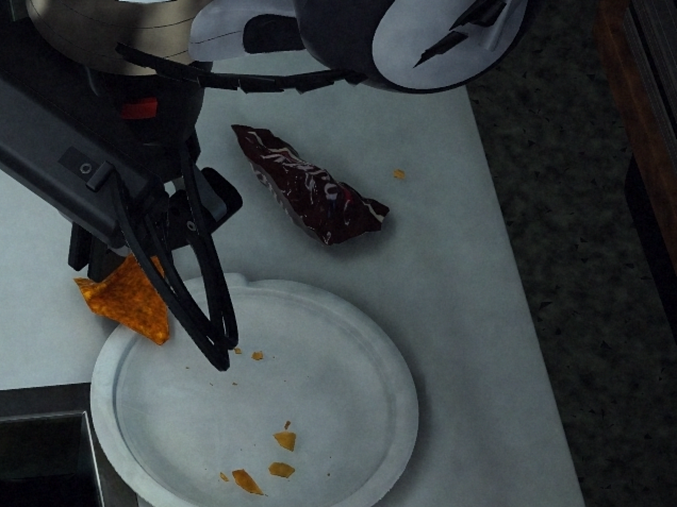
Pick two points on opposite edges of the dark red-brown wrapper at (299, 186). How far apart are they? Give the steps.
Actual size ≈ 2.8 cm
Edge pixels: (284, 211), (314, 164)
Apparent size = √((314 - 284)² + (211 - 164)²) = 56 px
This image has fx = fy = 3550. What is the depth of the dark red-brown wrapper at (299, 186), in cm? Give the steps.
Depth = focal length × actual size / apparent size = 3550 × 2.8 / 56 = 177.5 cm
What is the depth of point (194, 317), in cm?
139.6
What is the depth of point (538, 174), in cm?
288.6
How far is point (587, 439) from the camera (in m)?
2.728
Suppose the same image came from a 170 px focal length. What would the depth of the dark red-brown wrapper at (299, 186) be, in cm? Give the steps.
Depth = focal length × actual size / apparent size = 170 × 2.8 / 56 = 8.5 cm
